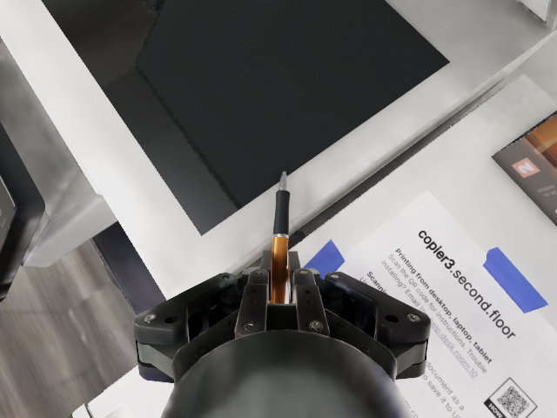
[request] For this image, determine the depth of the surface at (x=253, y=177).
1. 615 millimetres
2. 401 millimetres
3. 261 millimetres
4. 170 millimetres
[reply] 3
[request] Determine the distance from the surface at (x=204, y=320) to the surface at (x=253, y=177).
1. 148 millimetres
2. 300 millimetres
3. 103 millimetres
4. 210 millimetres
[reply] 1
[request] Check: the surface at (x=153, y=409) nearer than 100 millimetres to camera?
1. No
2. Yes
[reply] 1
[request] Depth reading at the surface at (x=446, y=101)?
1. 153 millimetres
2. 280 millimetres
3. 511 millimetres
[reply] 2
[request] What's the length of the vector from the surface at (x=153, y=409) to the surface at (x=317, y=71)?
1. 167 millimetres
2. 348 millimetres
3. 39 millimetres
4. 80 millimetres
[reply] 2
